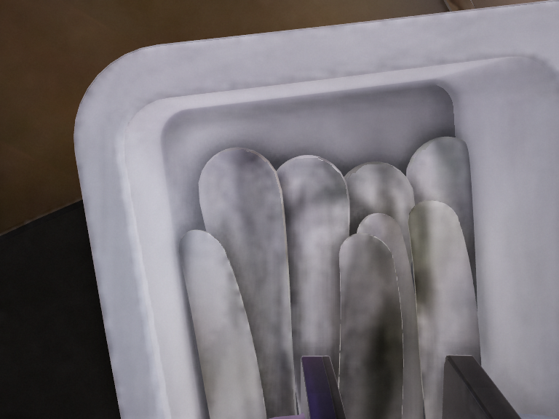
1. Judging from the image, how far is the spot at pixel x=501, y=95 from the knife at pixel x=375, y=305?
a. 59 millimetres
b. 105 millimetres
a
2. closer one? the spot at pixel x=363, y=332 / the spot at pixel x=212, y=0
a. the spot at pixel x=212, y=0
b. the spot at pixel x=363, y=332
b
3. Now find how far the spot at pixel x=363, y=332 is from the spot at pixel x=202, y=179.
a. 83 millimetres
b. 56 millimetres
b
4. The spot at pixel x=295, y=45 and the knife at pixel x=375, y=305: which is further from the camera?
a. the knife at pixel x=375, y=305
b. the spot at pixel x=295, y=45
a
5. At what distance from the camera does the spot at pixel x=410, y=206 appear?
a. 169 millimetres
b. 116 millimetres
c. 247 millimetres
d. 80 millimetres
a
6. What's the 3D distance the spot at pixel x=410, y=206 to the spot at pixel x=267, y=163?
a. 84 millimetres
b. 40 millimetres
b
